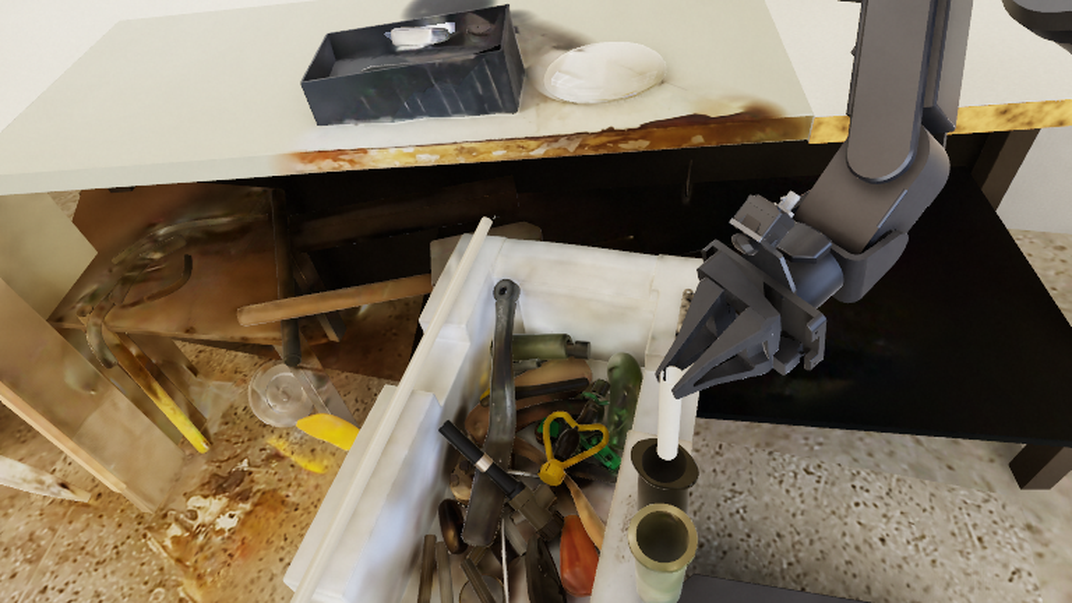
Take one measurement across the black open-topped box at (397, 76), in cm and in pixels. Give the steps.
Real size ≈ 24.9 cm
Endpoints: (303, 91), (521, 57)
Size in pixels = sqrt((521 - 303)^2 + (91 - 57)^2) = 221 px
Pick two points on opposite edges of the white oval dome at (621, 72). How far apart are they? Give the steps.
Real size ≈ 13.2 cm
Endpoints: (546, 72), (665, 72)
Size in pixels = 665 - 546 = 119 px
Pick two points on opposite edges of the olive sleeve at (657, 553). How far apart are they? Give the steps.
Real size ≈ 4.6 cm
Endpoints: (632, 553), (694, 553)
Size in pixels = 694 - 632 = 62 px
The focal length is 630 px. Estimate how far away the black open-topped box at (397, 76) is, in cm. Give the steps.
Depth = focal length * real size / size in pixels = 630 * 24.9 / 221 = 71.0 cm
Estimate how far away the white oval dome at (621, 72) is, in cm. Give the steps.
Depth = focal length * real size / size in pixels = 630 * 13.2 / 119 = 69.9 cm
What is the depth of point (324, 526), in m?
0.65
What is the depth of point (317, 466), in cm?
145.8
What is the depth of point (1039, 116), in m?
0.61
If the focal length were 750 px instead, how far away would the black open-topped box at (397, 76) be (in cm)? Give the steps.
Depth = focal length * real size / size in pixels = 750 * 24.9 / 221 = 84.5 cm
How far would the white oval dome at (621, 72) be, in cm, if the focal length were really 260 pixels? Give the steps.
Depth = focal length * real size / size in pixels = 260 * 13.2 / 119 = 28.8 cm
